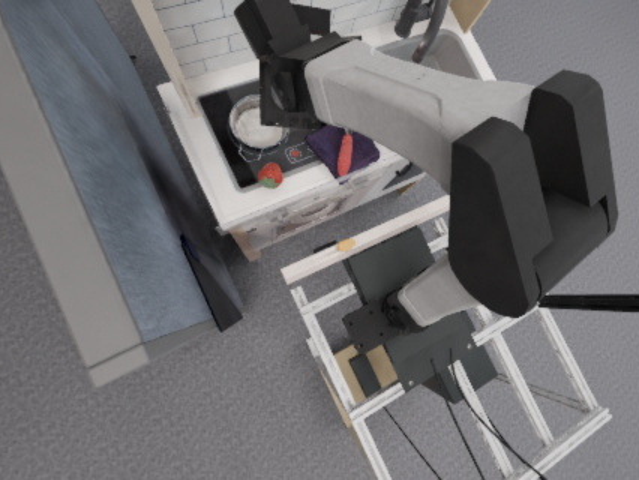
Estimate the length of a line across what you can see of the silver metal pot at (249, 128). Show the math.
Actual span: about 9.7 cm
Edges: (232, 106), (272, 149)
Span in pixels = sqrt((272 - 232)^2 + (149 - 106)^2) = 59 px
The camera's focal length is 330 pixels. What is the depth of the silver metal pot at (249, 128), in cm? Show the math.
Distance = focal length * actual span / span in pixels = 330 * 9.7 / 59 = 54.3 cm
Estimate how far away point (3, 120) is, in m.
0.278
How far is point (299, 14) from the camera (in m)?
0.415
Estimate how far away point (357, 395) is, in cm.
109.6
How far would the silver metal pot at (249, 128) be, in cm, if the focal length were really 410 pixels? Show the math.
Distance = focal length * actual span / span in pixels = 410 * 9.7 / 59 = 67.4 cm
